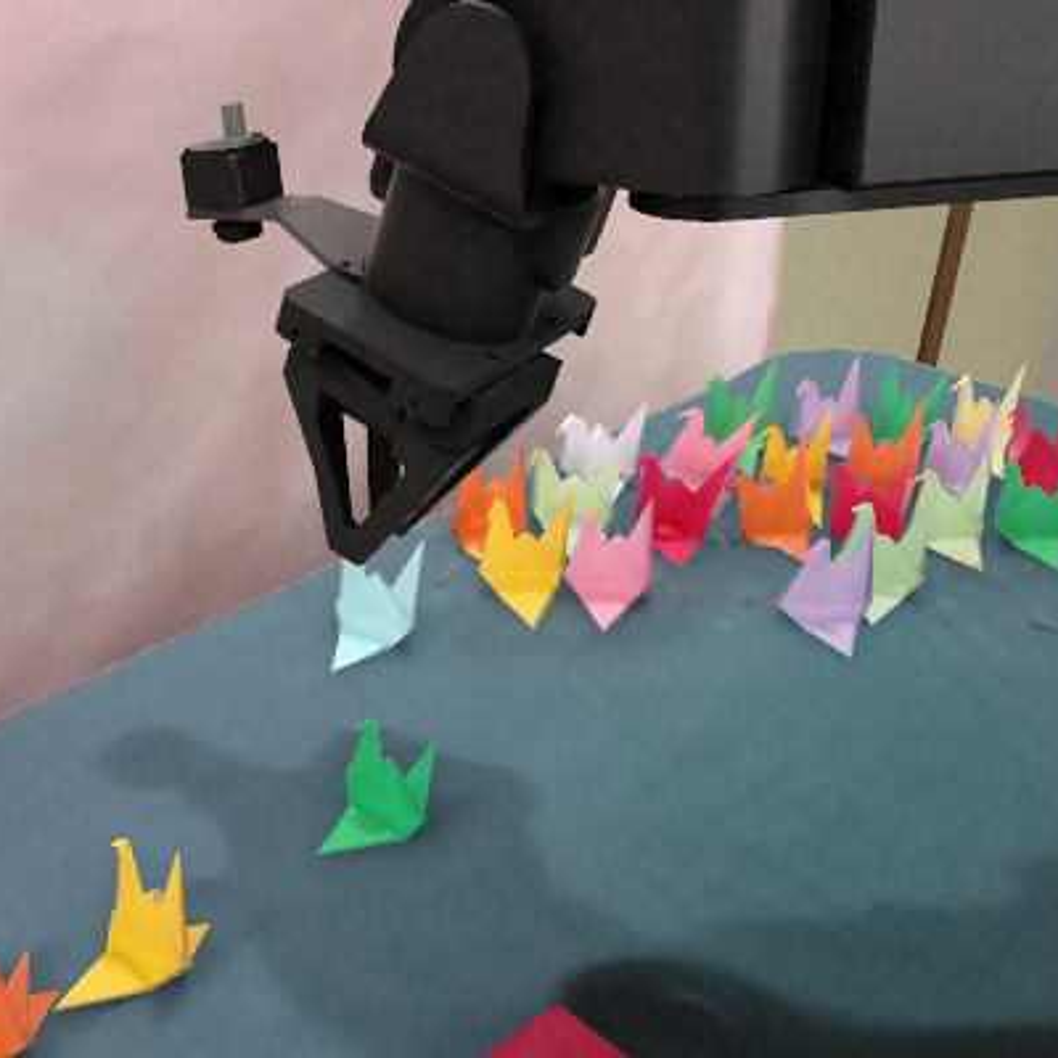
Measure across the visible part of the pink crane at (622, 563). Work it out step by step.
Physical size: about 3.6 cm
Endpoints: (569, 563), (653, 563)
Size in pixels = 653 - 569 = 84 px
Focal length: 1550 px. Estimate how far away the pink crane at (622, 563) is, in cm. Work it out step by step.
Distance from the camera = focal length * physical size / size in pixels = 1550 * 3.6 / 84 = 66.4 cm
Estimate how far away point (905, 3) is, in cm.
39.2
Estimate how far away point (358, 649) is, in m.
0.633
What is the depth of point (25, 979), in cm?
42.4
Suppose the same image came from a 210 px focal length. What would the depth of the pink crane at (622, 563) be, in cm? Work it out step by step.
Distance from the camera = focal length * physical size / size in pixels = 210 * 3.6 / 84 = 9.0 cm
